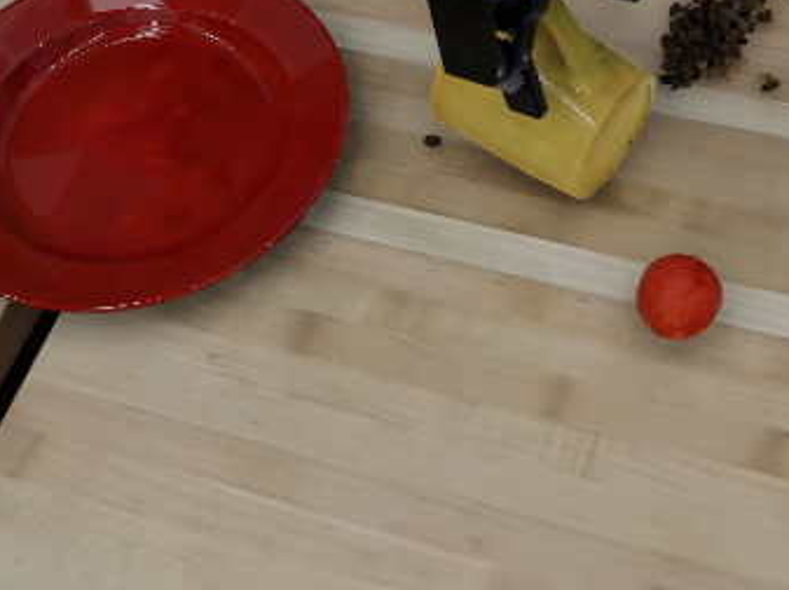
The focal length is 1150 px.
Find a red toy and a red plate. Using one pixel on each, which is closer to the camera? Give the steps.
Red toy: at (689, 289), depth ≈ 58.0 cm
Red plate: at (101, 127), depth ≈ 69.6 cm
Comparison: 58.0 < 69.6
Closer to the camera: red toy
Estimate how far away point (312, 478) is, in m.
0.581
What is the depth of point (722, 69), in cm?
70.2
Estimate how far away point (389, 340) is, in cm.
62.0
